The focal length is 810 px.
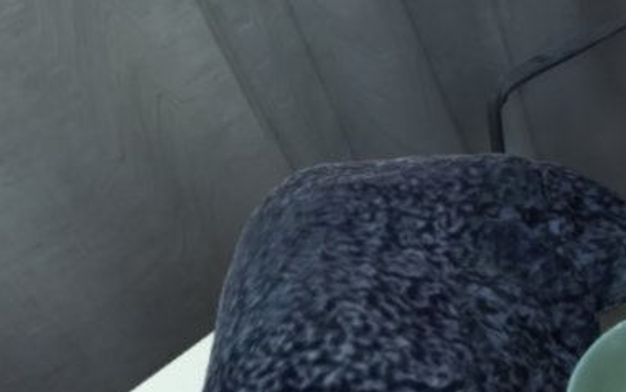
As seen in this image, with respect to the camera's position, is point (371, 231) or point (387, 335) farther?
point (371, 231)

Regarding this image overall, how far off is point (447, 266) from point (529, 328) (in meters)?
0.08

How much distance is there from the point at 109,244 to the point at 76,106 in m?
0.19

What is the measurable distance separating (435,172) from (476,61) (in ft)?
2.09

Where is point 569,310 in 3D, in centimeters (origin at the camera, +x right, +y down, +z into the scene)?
(19.8, 8.9, 61.5)

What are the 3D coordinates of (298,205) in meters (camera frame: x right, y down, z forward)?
(-0.012, 0.008, 0.721)

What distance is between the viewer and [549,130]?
4.913 feet

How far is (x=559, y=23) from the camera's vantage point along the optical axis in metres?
1.40

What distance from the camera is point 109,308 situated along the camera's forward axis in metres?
1.10

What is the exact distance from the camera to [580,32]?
1423 millimetres

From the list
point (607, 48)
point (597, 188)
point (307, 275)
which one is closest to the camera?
point (307, 275)

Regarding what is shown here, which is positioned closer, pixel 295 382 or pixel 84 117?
pixel 295 382

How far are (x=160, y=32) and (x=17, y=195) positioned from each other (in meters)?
0.26

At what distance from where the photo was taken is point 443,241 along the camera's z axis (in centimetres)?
64.4

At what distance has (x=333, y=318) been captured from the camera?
0.54 metres

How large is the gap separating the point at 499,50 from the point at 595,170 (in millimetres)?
410

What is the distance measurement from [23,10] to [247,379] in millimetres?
590

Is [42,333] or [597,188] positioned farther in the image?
[42,333]

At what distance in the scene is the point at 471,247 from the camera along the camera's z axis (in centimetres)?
63.6

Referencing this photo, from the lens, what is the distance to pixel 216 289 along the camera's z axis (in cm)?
117.2

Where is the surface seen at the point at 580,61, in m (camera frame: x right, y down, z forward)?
(0.493, -0.247, 1.451)

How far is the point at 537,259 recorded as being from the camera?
61.0 centimetres

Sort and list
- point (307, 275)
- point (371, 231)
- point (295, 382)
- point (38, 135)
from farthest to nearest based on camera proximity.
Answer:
point (38, 135), point (371, 231), point (307, 275), point (295, 382)
